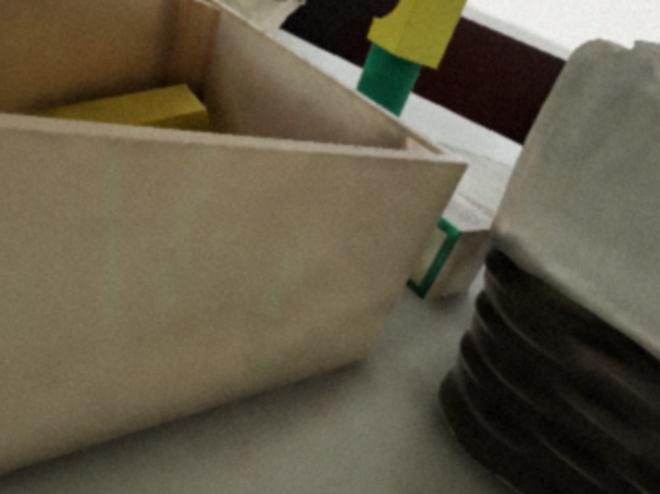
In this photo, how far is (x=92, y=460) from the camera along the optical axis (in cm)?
8.8

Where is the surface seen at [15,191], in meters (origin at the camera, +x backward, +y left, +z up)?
(-0.057, 0.036, 0.006)

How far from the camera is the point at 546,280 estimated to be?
91mm

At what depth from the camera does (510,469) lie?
0.114m

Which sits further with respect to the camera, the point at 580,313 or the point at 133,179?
the point at 580,313

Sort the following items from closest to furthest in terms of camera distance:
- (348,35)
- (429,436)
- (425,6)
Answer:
(429,436), (425,6), (348,35)

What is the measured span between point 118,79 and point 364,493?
160 mm

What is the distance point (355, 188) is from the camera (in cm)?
9.2

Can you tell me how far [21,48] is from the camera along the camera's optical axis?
15.9cm

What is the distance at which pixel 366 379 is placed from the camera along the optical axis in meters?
0.133

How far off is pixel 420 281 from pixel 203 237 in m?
0.115

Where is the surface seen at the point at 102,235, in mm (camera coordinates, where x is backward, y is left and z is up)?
(-66, 30, 1)

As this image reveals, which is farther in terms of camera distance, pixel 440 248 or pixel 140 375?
pixel 440 248

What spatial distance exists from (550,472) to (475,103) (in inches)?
40.20

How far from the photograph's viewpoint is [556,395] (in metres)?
0.102

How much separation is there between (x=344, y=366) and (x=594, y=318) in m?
0.066

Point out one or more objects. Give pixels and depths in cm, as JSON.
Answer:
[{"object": "yellow arch block", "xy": [421, 22], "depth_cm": 24.3}]

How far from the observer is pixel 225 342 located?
0.315ft
